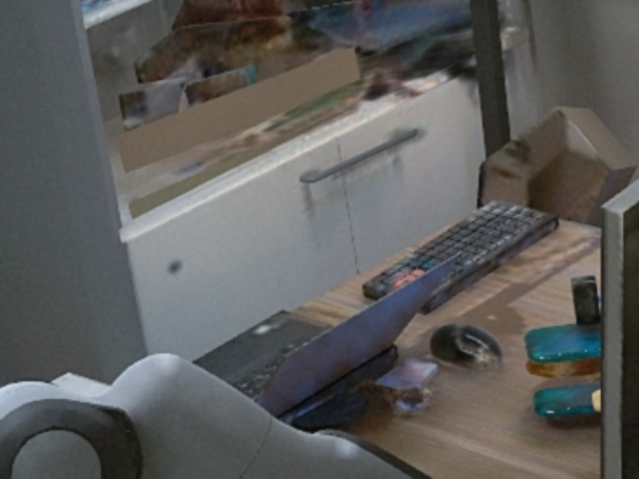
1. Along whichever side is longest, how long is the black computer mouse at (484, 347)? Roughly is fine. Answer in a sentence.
I make the black computer mouse at (484, 347) about 0.1 m.
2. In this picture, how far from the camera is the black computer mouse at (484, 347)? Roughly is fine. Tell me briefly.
Maybe 3.8 m.
